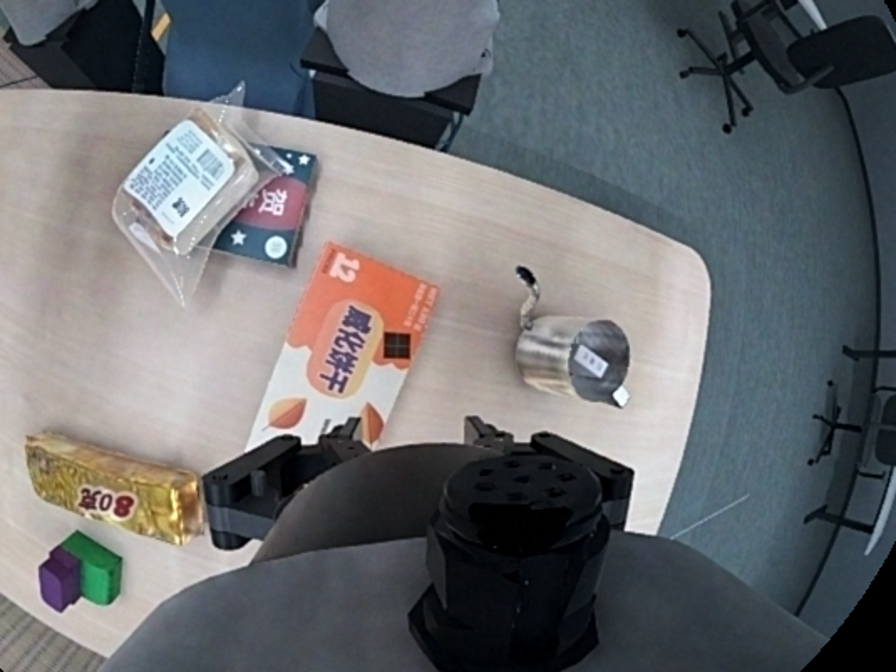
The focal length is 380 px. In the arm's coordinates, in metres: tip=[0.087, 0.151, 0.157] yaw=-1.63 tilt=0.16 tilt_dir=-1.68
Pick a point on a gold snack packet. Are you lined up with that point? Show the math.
Gold snack packet: pixel (138, 510)
Going straight down, the gripper lands at: (387, 393)
Offset right in the picture ≈ -0.210 m
Offset up in the picture ≈ -0.101 m
Picture right, in the arm's axes = (cos(yaw), sin(yaw)) = (cos(-1.63), sin(-1.63)) = (-0.059, -0.998)
Picture up, in the arm's axes = (-sin(yaw), cos(yaw)) = (0.998, -0.059)
Move = offset right * picture right + offset up * picture up = -0.210 * (-0.059, -0.998) + (-0.101) * (0.998, -0.059) = (-0.088, 0.216) m
New position = tip + move = (0.087, 0.151) + (-0.088, 0.216) = (-0.001, 0.367) m
Length of the move = sqrt((-0.088)^2 + 0.216^2) = 0.233 m
Lined up (within 0.02 m)? 0.233 >= 0.02, so no
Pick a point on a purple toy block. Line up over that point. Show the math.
Purple toy block: pixel (64, 557)
Going straight down, the gripper lands at: (387, 393)
Offset right in the picture ≈ -0.319 m
Offset up in the picture ≈ -0.179 m
Picture right, in the arm's axes = (cos(yaw), sin(yaw)) = (cos(-1.63), sin(-1.63)) = (-0.059, -0.998)
Picture up, in the arm's axes = (-sin(yaw), cos(yaw)) = (0.998, -0.059)
Move = offset right * picture right + offset up * picture up = -0.319 * (-0.059, -0.998) + (-0.179) * (0.998, -0.059) = (-0.160, 0.329) m
New position = tip + move = (0.087, 0.151) + (-0.160, 0.329) = (-0.073, 0.480) m
Length of the move = sqrt((-0.160)^2 + 0.329^2) = 0.366 m
Lined up already (within 0.02 m)? 0.366 >= 0.02, so no
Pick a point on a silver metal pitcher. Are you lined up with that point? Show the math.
Silver metal pitcher: pixel (536, 356)
Going straight down, the gripper lands at: (387, 393)
Offset right in the picture ≈ 0.114 m
Offset up in the picture ≈ 0.032 m
Picture right, in the arm's axes = (cos(yaw), sin(yaw)) = (cos(-1.63), sin(-1.63)) = (-0.059, -0.998)
Picture up, in the arm's axes = (-sin(yaw), cos(yaw)) = (0.998, -0.059)
Move = offset right * picture right + offset up * picture up = 0.114 * (-0.059, -0.998) + 0.032 * (0.998, -0.059) = (0.025, -0.116) m
New position = tip + move = (0.087, 0.151) + (0.025, -0.116) = (0.112, 0.035) m
Length of the move = sqrt(0.025^2 + (-0.116)^2) = 0.119 m
Lined up (within 0.02 m)? 0.119 >= 0.02, so no
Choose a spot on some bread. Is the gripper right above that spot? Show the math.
Bread: pixel (220, 148)
Going straight down, the gripper lands at: (387, 393)
Offset right in the picture ≈ -0.129 m
Offset up in the picture ≈ 0.179 m
Picture right, in the arm's axes = (cos(yaw), sin(yaw)) = (cos(-1.63), sin(-1.63)) = (-0.059, -0.998)
Picture up, in the arm's axes = (-sin(yaw), cos(yaw)) = (0.998, -0.059)
Move = offset right * picture right + offset up * picture up = -0.129 * (-0.059, -0.998) + 0.179 * (0.998, -0.059) = (0.186, 0.118) m
New position = tip + move = (0.087, 0.151) + (0.186, 0.118) = (0.273, 0.269) m
Length of the move = sqrt(0.186^2 + 0.118^2) = 0.220 m
Lined up (within 0.02 m)? 0.220 >= 0.02, so no
